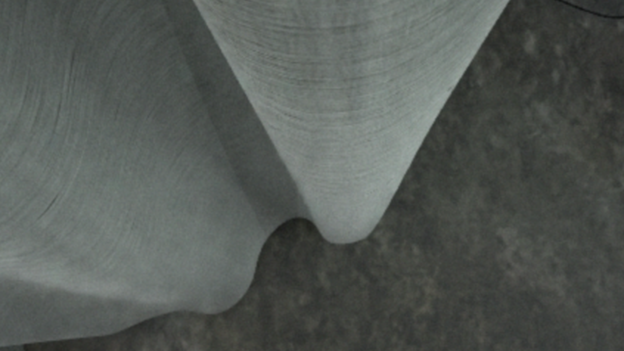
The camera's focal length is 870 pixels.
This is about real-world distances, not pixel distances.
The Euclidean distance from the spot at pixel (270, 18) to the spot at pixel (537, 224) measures 1.486 meters.
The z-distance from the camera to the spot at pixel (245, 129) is 0.769 meters.
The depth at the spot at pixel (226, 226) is 1.068 meters.
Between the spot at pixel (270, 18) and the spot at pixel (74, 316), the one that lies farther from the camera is the spot at pixel (74, 316).
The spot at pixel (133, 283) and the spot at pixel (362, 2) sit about 0.626 meters from each other.
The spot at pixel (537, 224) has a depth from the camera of 1.565 meters.
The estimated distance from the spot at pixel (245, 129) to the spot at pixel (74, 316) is 0.508 meters.
